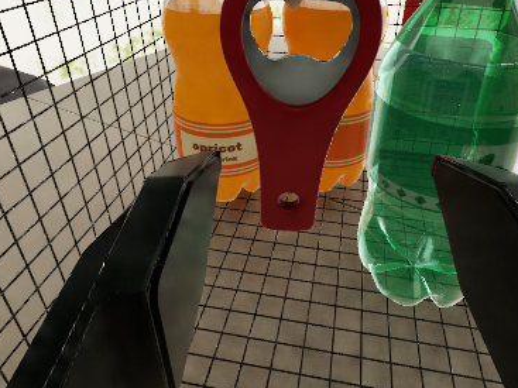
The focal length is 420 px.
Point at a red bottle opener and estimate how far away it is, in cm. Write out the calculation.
Location: (275, 92)
Edges: (224, 60), (348, 106)
Size in the image = √((348 − 224)² + (106 − 60)²) = 132 px
Physical size ≈ 4.0 cm
Depth = focal length × physical size / size in the image = 420 × 4.0 / 132 = 12.7 cm
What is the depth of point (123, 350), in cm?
5.9
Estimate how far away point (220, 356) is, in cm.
18.9
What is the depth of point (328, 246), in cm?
25.4
